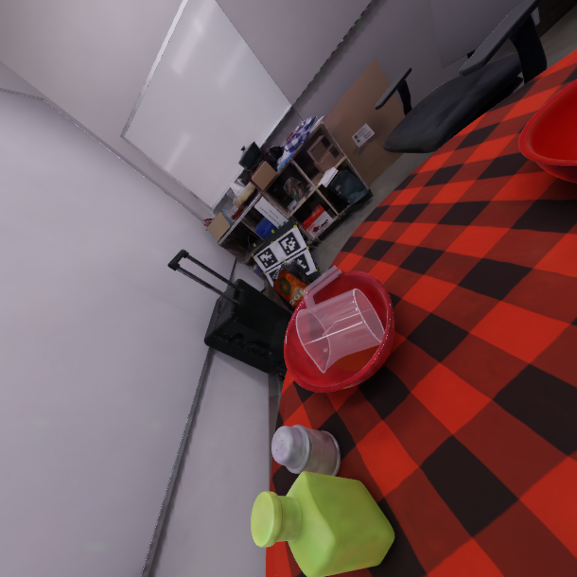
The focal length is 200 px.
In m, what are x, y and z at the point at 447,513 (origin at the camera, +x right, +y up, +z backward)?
(0.115, -0.161, -0.144)

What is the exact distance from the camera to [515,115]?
28.8 cm

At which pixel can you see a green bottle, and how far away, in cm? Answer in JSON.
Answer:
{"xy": [332, 531], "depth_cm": 12.1}

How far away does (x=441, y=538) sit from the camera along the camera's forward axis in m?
0.14

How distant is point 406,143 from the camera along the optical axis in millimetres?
1011

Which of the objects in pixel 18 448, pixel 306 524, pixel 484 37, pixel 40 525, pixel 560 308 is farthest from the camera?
pixel 484 37

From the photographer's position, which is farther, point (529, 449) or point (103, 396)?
point (103, 396)

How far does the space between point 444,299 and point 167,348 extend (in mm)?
1140

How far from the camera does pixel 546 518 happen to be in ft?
0.39

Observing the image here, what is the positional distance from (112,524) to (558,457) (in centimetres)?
98.6

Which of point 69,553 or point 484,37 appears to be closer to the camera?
point 69,553

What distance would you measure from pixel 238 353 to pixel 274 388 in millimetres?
384

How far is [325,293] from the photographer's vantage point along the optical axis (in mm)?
319

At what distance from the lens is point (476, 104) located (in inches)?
31.18

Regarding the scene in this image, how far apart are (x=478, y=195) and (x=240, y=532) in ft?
4.14

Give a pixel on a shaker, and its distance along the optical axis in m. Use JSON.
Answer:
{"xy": [320, 446], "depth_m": 0.202}

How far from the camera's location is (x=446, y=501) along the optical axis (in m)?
0.15

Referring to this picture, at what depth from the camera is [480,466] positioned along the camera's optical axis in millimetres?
144

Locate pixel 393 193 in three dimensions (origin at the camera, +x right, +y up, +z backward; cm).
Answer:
(21.9, 19.8, -40.3)
